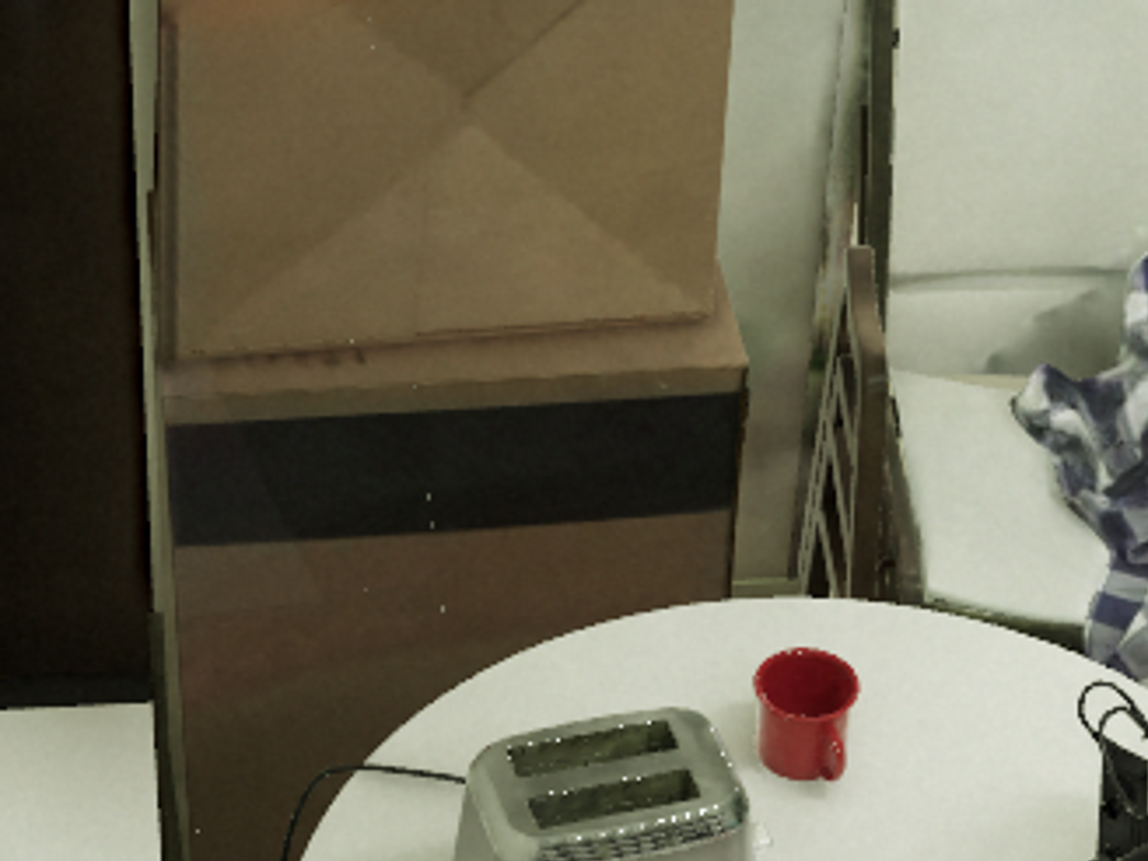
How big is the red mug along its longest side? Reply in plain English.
That's around 12 centimetres.
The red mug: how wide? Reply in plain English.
Maybe 8 centimetres.
